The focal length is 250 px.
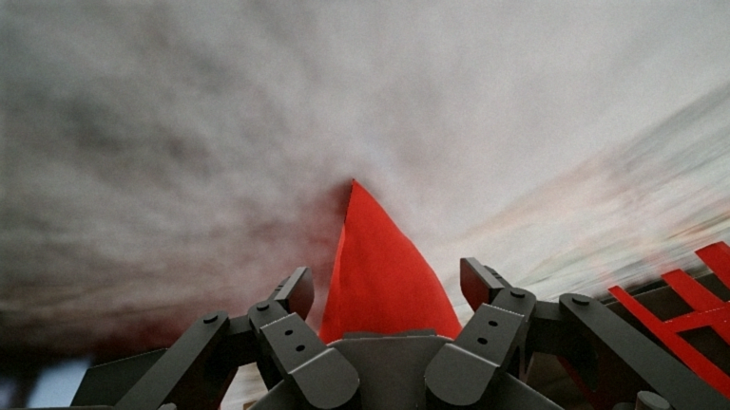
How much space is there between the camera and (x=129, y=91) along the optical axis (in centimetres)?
7.8

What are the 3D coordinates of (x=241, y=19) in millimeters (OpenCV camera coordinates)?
(-35, -53, 71)

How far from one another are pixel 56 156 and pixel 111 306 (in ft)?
0.459

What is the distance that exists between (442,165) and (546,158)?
7.7cm

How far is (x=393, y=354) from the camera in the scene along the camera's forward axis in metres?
0.072

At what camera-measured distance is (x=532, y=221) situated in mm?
237

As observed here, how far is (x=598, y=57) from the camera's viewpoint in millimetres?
110

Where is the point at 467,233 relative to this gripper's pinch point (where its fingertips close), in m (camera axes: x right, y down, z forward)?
(0.080, -0.015, 0.073)

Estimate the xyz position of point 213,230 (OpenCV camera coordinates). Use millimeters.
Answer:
(-84, 14, 137)

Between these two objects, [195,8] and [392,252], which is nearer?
[195,8]

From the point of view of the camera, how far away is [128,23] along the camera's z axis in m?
0.066

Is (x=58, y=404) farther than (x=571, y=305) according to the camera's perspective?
Yes

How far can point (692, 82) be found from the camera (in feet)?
0.453

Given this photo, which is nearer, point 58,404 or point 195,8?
point 195,8

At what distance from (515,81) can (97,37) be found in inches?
5.73

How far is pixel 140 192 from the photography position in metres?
0.107

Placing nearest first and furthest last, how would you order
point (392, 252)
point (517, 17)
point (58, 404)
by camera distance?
point (517, 17)
point (392, 252)
point (58, 404)

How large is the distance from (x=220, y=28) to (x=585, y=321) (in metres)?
0.141

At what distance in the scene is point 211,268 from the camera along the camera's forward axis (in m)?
0.166

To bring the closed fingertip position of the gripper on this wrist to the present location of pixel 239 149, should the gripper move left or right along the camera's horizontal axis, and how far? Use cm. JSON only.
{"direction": "left", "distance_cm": 6.4}

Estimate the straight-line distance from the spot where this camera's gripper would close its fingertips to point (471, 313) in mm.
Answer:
526

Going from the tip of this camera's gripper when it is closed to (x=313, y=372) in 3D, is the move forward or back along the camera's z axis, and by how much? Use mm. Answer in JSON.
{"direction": "back", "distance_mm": 92}

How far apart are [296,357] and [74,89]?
102mm

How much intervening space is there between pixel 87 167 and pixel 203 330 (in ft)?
0.248

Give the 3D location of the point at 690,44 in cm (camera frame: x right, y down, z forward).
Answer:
(15.4, -7.6, 11.7)

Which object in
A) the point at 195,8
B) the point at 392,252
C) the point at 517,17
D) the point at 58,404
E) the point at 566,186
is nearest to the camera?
the point at 195,8

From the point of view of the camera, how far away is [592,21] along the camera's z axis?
0.317ft
